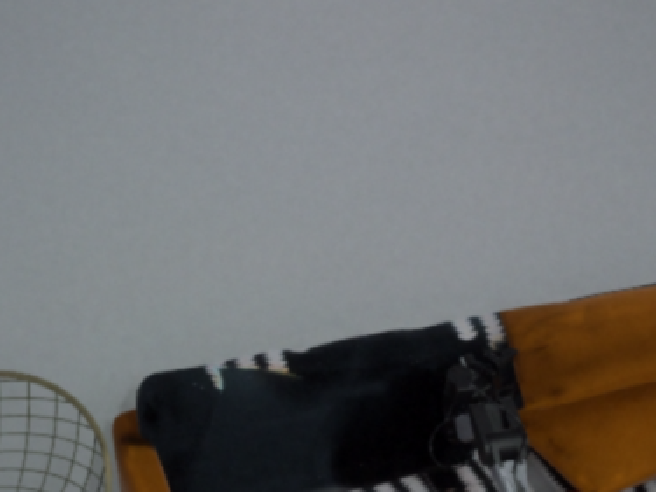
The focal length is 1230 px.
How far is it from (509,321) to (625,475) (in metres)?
0.47

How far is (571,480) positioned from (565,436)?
0.379 ft

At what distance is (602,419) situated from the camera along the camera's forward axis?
2765 millimetres

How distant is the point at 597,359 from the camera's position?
266.6cm

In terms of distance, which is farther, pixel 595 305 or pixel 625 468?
pixel 595 305

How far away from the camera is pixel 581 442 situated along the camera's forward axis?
2731 millimetres

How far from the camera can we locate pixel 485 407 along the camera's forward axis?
2.46m

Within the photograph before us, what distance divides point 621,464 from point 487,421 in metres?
0.42

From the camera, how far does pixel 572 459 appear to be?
106.71 inches

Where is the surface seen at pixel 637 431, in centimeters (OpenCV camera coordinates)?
(68.4, 41.0, 270.3)

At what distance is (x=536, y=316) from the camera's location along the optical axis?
113.22 inches

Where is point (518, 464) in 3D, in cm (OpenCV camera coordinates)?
(37.0, 42.5, 237.8)

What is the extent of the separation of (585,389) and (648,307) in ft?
0.90

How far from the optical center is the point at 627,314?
276.1 centimetres

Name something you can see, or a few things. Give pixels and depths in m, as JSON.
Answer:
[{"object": "orange pillow", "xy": [557, 366], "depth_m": 2.696}]

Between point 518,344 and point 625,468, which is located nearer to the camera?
point 625,468

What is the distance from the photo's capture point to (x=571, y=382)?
265.3cm
